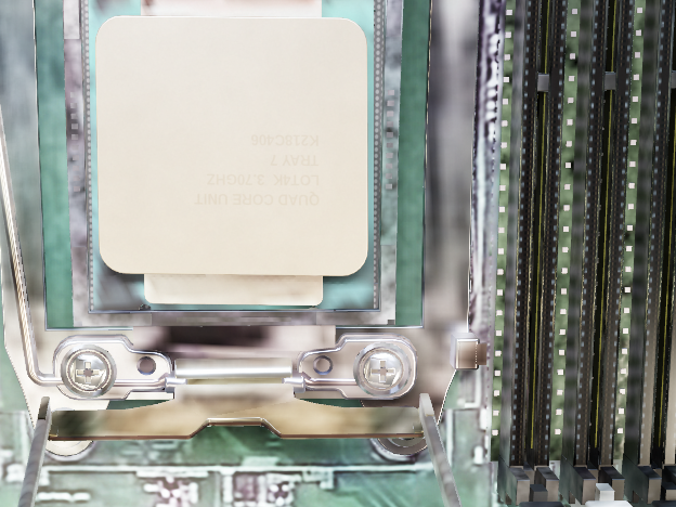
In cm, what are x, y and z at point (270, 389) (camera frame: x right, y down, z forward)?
(-1.1, 2.2, 20.5)

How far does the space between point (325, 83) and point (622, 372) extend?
7.0cm

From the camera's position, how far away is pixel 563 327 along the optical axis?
216 mm

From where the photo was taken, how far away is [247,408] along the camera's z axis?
200 millimetres

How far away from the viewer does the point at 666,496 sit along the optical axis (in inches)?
8.19

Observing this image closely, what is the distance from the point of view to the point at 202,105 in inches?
7.78

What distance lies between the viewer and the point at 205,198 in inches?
7.88

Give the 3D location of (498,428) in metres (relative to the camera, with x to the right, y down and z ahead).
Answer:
(0.027, 0.029, 0.218)

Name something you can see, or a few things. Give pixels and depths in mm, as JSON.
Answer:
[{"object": "cpu", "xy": [195, 131], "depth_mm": 198}]

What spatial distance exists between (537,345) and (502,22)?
52 mm

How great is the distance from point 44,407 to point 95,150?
4.1 cm

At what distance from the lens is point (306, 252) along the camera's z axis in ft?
0.667

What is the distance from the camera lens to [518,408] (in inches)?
8.31

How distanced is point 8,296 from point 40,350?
1.0 cm

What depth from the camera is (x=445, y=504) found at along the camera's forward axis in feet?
0.587
